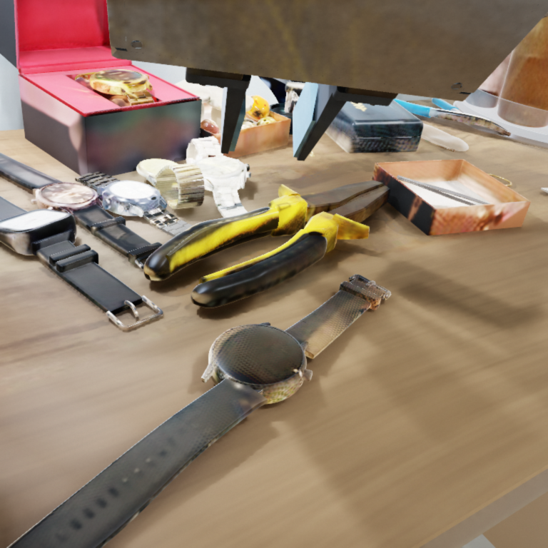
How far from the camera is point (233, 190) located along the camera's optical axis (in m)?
0.428

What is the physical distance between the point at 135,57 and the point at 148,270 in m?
0.122

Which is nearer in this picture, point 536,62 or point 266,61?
point 266,61

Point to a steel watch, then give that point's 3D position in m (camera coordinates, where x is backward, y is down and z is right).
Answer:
(117, 197), at (-0.386, -0.051, -0.103)

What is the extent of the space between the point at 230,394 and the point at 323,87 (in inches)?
5.87

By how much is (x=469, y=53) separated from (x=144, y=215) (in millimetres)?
231

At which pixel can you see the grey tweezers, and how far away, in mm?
[426,185], 443 mm

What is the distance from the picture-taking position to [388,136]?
1.807ft

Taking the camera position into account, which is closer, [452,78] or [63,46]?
[452,78]

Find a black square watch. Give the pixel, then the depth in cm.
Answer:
(55, 238), 33.9 cm

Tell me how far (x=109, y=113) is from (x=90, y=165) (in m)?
0.041

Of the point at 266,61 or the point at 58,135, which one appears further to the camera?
the point at 58,135

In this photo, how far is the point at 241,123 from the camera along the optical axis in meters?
0.288

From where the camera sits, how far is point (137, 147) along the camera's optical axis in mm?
449

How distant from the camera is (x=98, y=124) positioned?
0.416 m

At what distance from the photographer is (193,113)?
0.473 metres

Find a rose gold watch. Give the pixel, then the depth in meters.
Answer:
[78,202], 0.380 meters

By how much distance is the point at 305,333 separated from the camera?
29.1 centimetres

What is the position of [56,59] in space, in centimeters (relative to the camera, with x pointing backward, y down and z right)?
(-48.3, -17.7, -17.9)

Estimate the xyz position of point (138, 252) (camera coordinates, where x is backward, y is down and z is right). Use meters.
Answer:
(-0.340, -0.012, -0.079)

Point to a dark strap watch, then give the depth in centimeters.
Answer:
(271, 374), 25.4 centimeters

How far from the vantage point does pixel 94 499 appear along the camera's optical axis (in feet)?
0.657

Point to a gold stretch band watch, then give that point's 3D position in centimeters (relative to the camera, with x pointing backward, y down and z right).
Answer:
(165, 181), at (-44.2, -7.0, -8.2)
